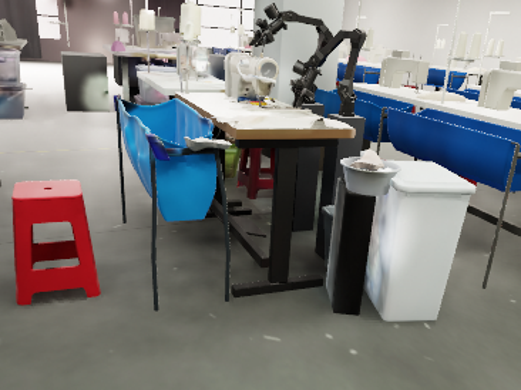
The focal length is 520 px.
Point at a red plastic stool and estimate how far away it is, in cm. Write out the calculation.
Location: (27, 209)
Endpoints: (45, 180), (57, 290)
Size in pixels = √((57 − 45)² + (290 − 180)²) = 111 px
Physical size ≈ 48.4 cm
Depth = focal length × physical size ÷ size in pixels = 520 × 48.4 ÷ 111 = 226.7 cm
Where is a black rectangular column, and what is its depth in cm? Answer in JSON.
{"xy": [343, 271], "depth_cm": 225.3}
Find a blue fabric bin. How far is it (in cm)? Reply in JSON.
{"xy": [151, 128], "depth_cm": 298.6}
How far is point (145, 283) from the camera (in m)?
2.476
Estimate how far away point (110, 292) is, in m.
2.375
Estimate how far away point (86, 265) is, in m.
2.266
